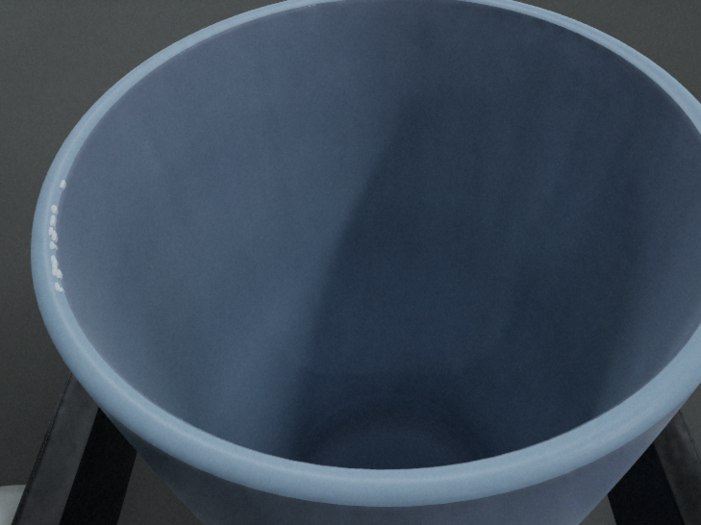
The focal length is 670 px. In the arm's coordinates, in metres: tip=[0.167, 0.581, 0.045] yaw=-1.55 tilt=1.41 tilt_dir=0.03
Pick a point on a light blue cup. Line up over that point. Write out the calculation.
Light blue cup: at (299, 329)
Where the gripper would land: (375, 433)
Error right in the image ~ -0.016 m
Error up in the image ~ 0.008 m
Image right, in the arm's axes = (cos(yaw), sin(yaw)) = (cos(-1.55), sin(-1.55)) = (0.021, -1.000)
Image up, in the arm's axes = (-sin(yaw), cos(yaw)) = (1.000, 0.021)
Move = error right * image right + error up * image up = -0.016 * (0.021, -1.000) + 0.008 * (1.000, 0.021) = (0.008, 0.016) m
Target = tip + move = (0.167, 0.581) + (0.008, 0.016) = (0.175, 0.597) m
Distance to move = sqrt(0.008**2 + 0.016**2) = 0.018 m
Lined up already (within 0.02 m)? 0.018 < 0.02, so yes
